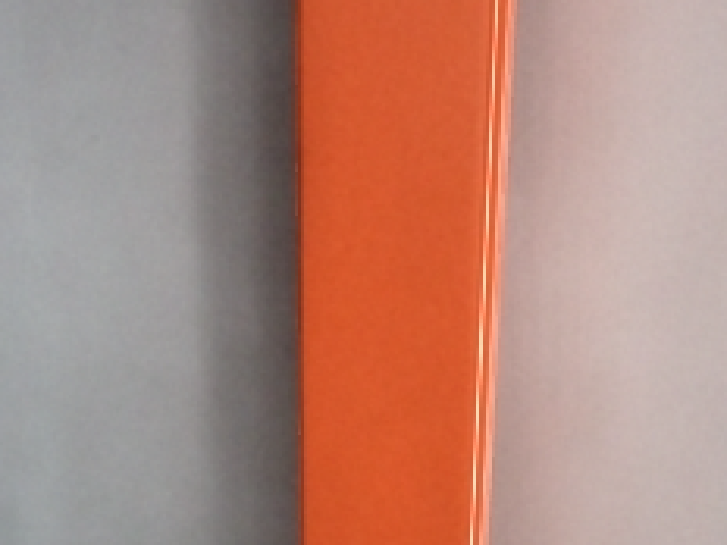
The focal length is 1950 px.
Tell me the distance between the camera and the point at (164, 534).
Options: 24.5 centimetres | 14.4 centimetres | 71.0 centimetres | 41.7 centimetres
24.5 centimetres
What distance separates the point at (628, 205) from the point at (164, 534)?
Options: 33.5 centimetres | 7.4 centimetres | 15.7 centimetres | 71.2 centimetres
7.4 centimetres
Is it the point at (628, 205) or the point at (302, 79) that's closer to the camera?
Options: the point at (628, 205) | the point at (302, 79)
the point at (302, 79)
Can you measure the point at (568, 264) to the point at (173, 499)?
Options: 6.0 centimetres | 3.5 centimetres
6.0 centimetres
